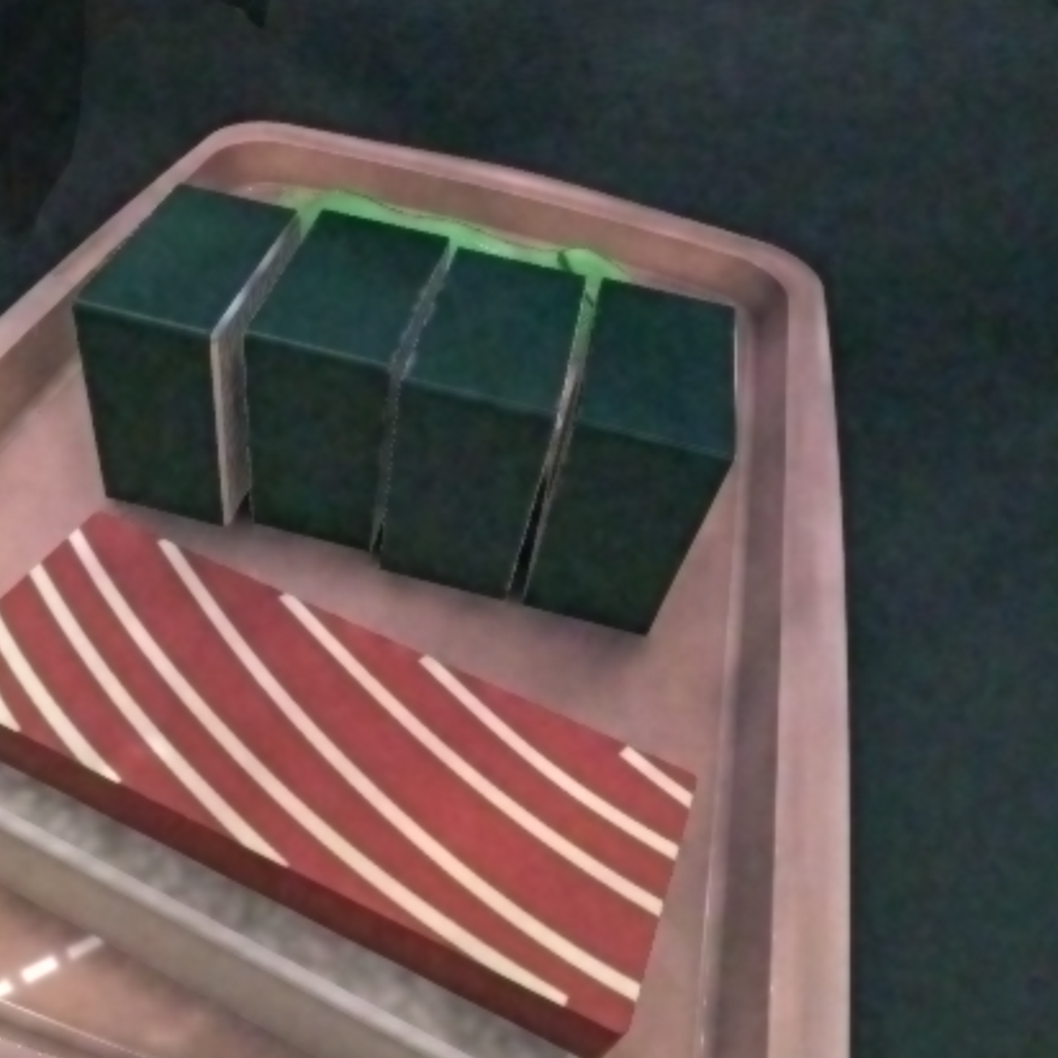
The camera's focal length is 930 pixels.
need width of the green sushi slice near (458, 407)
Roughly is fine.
0.02 m

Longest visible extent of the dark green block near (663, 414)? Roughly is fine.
0.05 m

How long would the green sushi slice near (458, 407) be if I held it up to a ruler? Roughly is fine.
0.05 m

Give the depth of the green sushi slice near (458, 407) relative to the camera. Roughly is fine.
0.12 m

